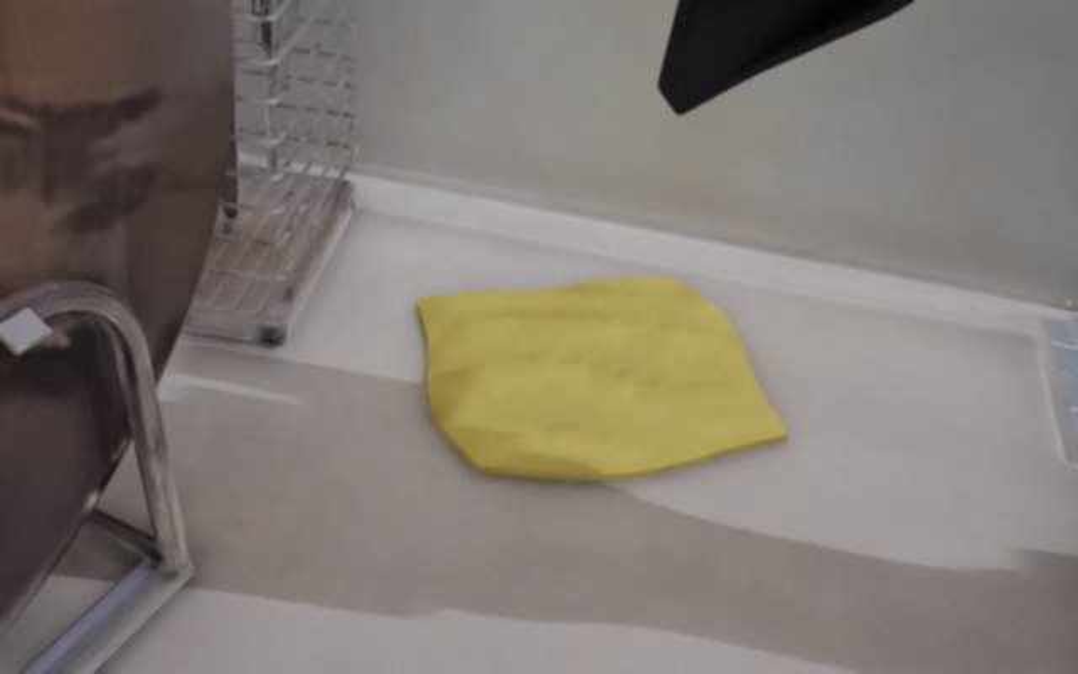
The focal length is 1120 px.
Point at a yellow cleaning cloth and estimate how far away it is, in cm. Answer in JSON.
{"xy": [672, 391], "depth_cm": 54.2}
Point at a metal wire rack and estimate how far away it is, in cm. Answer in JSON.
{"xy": [272, 223], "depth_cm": 62.8}
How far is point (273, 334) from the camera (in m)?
0.560
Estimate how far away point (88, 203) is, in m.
0.355
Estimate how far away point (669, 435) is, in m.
0.522
